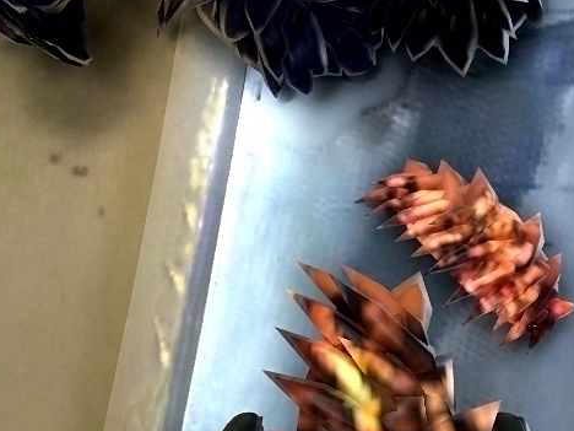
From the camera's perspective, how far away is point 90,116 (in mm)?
216

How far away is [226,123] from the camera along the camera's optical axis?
0.210 metres

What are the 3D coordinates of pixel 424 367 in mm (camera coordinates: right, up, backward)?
(20, -22, -91)

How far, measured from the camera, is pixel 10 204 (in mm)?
214

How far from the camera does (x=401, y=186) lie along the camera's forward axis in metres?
0.182

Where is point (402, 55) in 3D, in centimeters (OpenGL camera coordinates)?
(3.9, 5.3, -20.7)

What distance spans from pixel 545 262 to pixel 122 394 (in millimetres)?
131

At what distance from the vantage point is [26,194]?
214 mm

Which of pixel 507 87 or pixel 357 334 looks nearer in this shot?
pixel 357 334

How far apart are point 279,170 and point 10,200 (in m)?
0.084

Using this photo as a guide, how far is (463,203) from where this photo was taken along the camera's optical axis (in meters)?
0.174

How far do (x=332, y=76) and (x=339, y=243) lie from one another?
0.055 metres

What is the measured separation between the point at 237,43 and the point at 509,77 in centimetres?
8.8

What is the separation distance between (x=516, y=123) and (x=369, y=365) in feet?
0.444

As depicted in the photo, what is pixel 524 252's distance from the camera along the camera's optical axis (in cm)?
17.0

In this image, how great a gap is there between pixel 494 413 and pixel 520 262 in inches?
3.48

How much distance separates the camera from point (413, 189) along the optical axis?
7.25 inches

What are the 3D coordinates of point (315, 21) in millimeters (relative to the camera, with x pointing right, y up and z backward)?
(9, 57, -189)

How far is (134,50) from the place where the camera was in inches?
8.63
